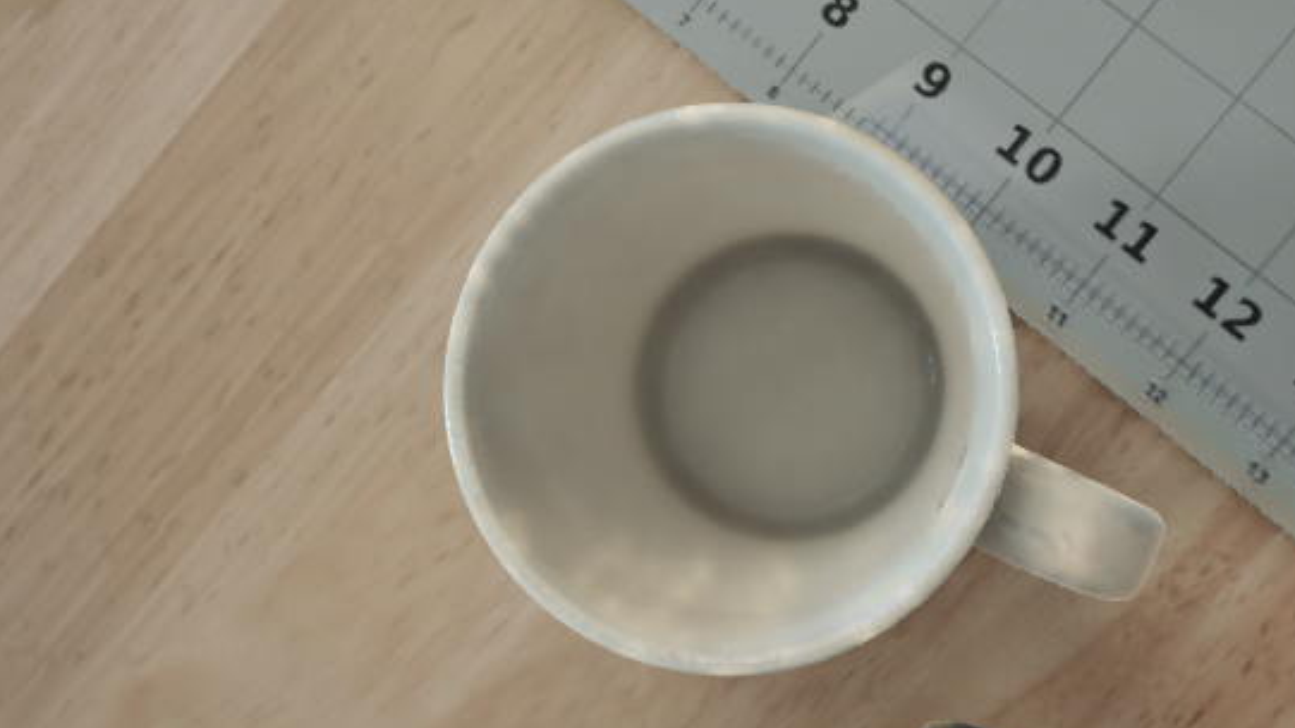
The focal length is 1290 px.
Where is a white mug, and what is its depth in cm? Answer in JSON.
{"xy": [716, 470], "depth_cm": 27.2}
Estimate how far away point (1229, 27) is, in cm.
26.3
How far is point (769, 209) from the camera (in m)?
0.239
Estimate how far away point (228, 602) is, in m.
0.294
